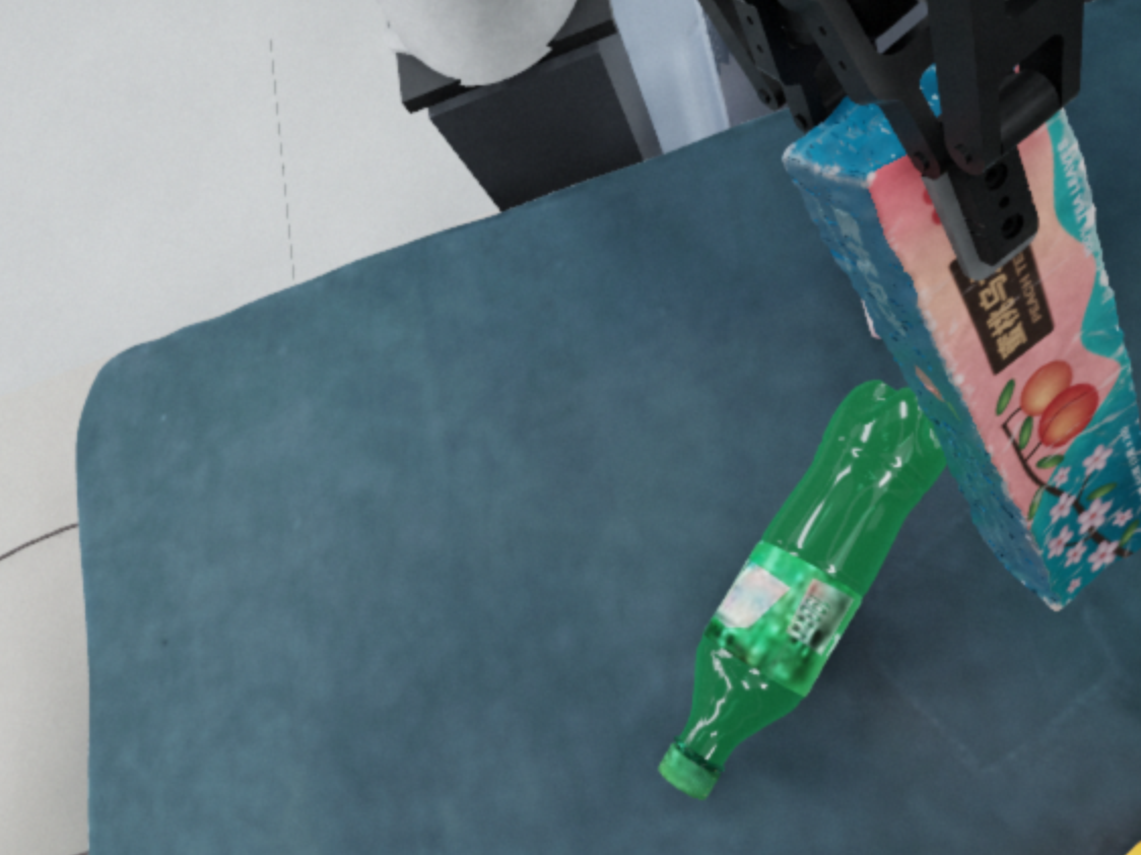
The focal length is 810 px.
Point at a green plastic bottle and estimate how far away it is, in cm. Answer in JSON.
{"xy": [756, 681], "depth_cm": 41.6}
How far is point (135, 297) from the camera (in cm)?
174.2
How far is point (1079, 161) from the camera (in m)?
0.21
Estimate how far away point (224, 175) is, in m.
1.72
